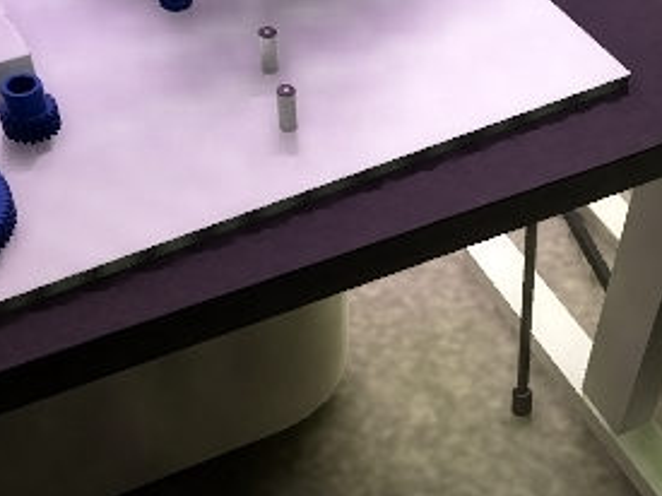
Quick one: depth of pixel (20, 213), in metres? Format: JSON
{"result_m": 0.439}
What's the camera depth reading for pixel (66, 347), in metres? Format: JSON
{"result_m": 0.400}
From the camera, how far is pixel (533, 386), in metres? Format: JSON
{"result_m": 1.380}
